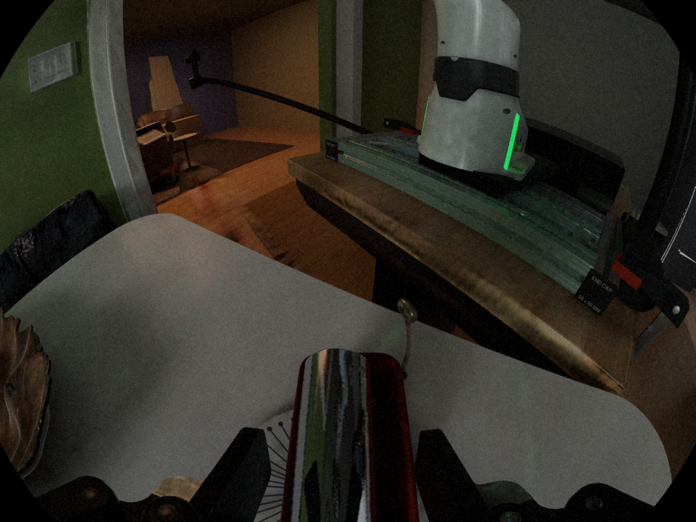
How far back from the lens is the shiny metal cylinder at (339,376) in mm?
103 mm
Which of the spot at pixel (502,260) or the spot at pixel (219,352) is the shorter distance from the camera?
the spot at pixel (219,352)
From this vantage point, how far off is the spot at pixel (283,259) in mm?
1479 mm
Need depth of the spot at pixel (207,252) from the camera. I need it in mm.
280 mm
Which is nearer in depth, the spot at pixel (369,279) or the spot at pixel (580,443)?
the spot at pixel (580,443)
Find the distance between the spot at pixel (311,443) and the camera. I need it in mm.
80 mm
